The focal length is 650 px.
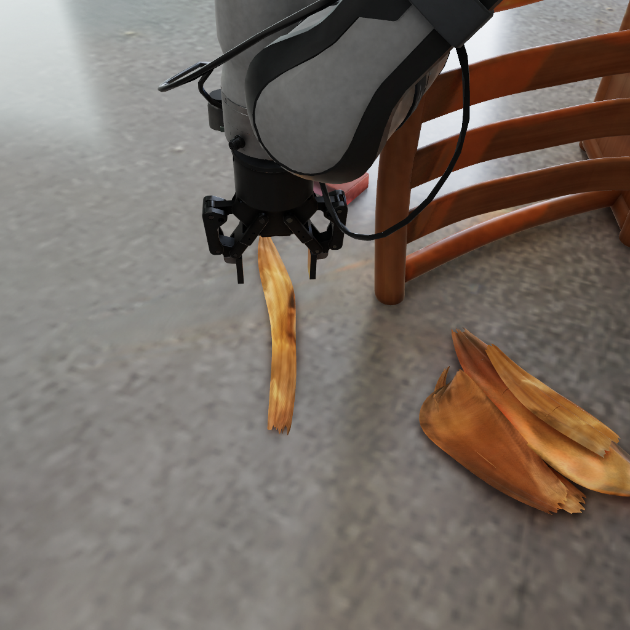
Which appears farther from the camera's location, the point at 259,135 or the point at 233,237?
the point at 233,237

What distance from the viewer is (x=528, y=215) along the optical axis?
0.855 metres

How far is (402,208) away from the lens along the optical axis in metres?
0.687

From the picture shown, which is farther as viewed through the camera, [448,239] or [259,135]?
[448,239]

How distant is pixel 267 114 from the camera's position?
403 millimetres

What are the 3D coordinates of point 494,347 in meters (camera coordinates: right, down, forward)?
(0.196, 0.035, 0.709)

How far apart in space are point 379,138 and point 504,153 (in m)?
0.363

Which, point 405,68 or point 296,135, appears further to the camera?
point 296,135

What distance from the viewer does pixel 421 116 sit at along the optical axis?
0.613 metres

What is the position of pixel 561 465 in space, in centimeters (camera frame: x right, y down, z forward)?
(23.6, 14.4, 62.4)

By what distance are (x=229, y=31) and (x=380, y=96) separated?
0.549 ft

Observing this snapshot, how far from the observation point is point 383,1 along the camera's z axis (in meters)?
0.341

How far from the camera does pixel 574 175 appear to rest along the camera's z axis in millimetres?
776

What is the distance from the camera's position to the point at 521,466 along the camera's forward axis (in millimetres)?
637

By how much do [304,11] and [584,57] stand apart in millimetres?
403

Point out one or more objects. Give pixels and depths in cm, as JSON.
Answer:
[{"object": "broad orange husk", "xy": [531, 480], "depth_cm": 62.8}, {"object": "tan husk", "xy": [560, 419], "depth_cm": 63.8}, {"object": "long golden husk", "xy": [280, 364], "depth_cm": 72.3}, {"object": "wooden chair", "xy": [574, 64], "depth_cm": 65.5}]

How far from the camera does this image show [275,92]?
1.288 feet

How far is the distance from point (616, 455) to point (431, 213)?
1.024ft
